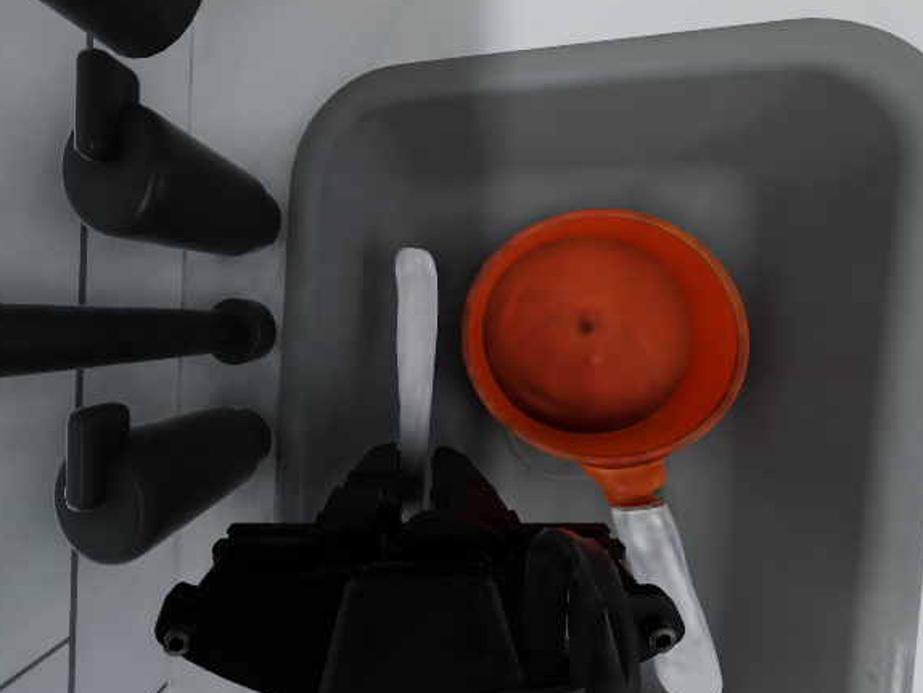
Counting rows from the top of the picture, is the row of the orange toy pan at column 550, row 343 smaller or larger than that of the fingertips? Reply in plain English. The row number is smaller for the orange toy pan at column 550, row 343.
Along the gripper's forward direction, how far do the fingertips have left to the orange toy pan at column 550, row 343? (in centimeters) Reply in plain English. Along the tool axis, the orange toy pan at column 550, row 343 sits beyond the tool tip by 1.8 cm.
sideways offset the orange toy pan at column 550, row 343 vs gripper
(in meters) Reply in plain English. Lining my fingers up with the orange toy pan at column 550, row 343 takes a sideways move of 0.056 m right.
